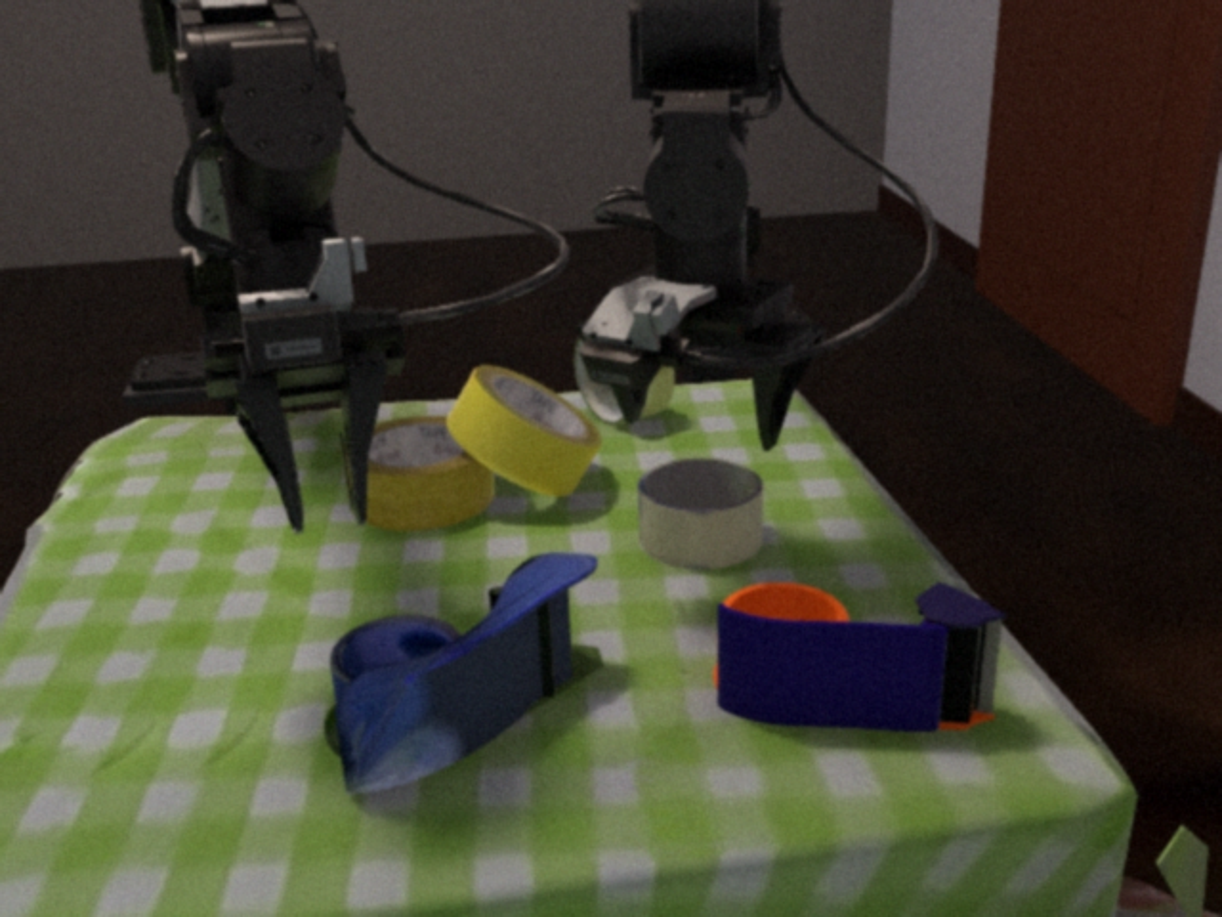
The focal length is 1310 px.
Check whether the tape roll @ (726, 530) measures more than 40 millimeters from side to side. Yep.
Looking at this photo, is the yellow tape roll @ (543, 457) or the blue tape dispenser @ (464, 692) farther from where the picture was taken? Between the yellow tape roll @ (543, 457) and the blue tape dispenser @ (464, 692), the more distant from the lens is the yellow tape roll.
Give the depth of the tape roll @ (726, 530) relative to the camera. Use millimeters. Relative to the camera, the tape roll @ (726, 530) sits at a depth of 854 millimeters.
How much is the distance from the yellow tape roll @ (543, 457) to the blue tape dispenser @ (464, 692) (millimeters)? A straight line from the yellow tape roll @ (543, 457) to the blue tape dispenser @ (464, 692) would be 272 millimeters long.
